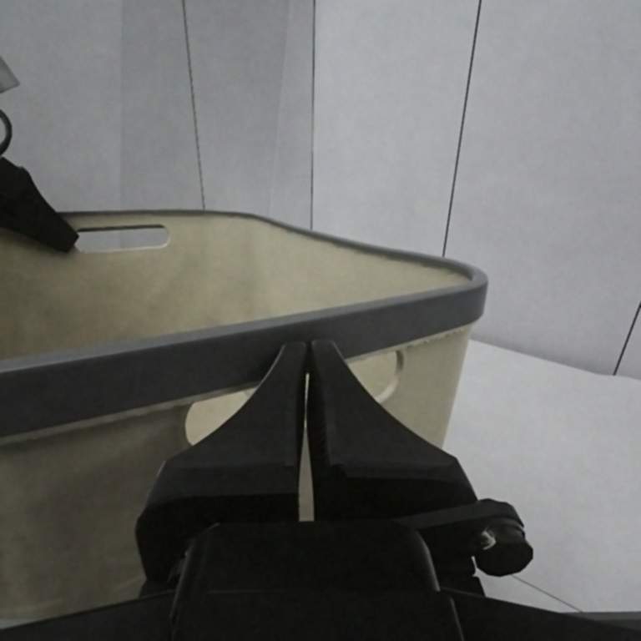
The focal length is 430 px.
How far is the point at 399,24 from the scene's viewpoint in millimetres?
922

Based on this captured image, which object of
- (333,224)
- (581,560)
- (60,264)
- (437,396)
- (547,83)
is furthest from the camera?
(333,224)

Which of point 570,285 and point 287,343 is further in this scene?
point 570,285

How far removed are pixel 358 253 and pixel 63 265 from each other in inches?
11.07

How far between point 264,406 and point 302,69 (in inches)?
46.09

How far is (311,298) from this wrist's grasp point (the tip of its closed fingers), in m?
0.23

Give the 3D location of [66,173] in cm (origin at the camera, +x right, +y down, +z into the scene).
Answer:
(-39.9, -23.1, 67.7)

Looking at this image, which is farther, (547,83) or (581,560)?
(547,83)

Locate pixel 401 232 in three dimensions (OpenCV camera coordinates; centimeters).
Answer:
(20.0, -21.8, 106.8)

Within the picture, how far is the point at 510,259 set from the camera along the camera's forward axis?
0.96m

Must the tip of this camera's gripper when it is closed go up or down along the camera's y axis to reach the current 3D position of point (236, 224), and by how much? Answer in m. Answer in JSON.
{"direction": "up", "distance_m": 0.115}

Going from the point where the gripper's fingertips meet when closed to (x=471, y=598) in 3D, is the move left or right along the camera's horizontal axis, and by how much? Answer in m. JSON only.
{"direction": "right", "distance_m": 0.019}

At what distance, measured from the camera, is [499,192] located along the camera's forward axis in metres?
0.93

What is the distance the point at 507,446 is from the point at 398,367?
2.064ft

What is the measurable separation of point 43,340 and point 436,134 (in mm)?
869

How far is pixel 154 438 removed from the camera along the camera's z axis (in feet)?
0.39

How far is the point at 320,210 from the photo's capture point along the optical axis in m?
1.19

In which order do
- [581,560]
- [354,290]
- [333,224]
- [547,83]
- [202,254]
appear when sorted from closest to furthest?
1. [354,290]
2. [202,254]
3. [581,560]
4. [547,83]
5. [333,224]

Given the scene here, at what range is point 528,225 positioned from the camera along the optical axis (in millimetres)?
920

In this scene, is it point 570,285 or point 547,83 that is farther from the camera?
point 570,285

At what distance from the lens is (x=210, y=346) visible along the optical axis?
0.11 metres

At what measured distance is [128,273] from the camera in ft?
1.41

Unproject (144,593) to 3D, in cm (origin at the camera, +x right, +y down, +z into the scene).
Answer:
(-2.6, 4.1, 6.5)

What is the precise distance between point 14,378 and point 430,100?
1.02m

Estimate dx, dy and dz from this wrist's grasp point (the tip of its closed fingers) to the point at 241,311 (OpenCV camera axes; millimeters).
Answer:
(-84, -24, 345)

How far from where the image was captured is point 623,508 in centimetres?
59.7
